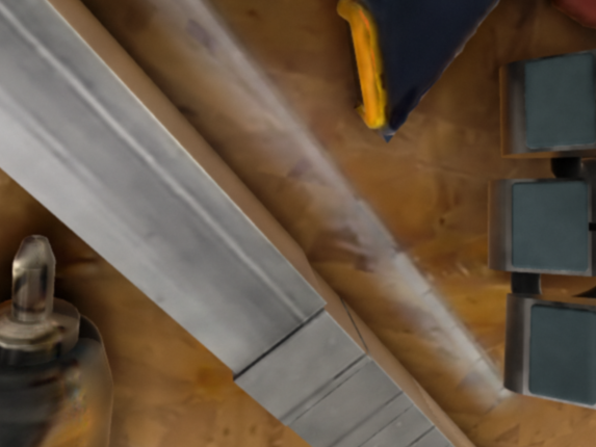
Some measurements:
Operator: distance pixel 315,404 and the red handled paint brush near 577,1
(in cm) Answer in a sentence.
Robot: Measured in 3D, the distance from pixel 315,404 to the red handled paint brush near 577,1 is 14.1 centimeters.
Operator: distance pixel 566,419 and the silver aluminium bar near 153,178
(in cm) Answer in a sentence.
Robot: Measured in 3D, the distance from pixel 566,419 to the silver aluminium bar near 153,178 is 21.1 centimeters.
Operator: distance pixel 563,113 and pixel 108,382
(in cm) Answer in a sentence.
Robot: Measured in 3D, the distance from pixel 563,113 to pixel 108,382 is 13.8 centimeters.
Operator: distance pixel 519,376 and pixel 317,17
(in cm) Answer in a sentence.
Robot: Measured in 3D, the distance from pixel 519,376 to pixel 317,17 is 11.0 centimeters.
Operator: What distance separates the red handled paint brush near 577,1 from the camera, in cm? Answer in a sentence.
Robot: The red handled paint brush near 577,1 has a depth from the camera of 15.2 centimeters.
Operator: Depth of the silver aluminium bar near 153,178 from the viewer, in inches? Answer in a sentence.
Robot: In camera coordinates, the silver aluminium bar near 153,178 has a depth of 4.8 inches.
